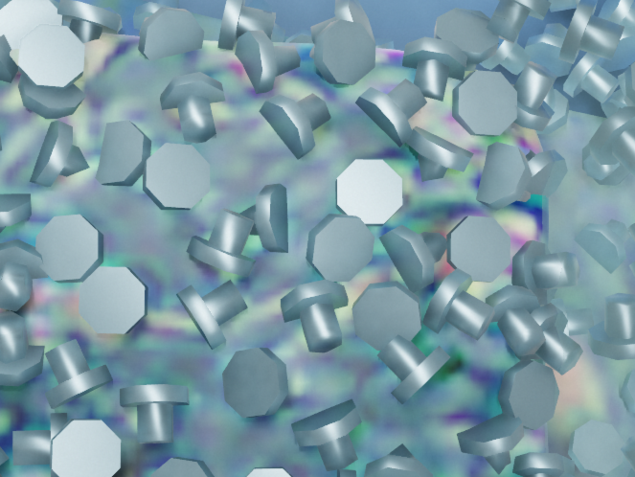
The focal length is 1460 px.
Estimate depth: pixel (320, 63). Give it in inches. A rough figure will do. 5 inches
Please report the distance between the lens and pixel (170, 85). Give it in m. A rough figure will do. 0.13 meters
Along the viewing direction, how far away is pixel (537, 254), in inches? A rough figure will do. 5 inches
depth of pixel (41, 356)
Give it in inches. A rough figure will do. 5 inches
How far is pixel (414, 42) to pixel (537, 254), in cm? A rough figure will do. 2 centimeters
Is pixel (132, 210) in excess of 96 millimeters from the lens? yes
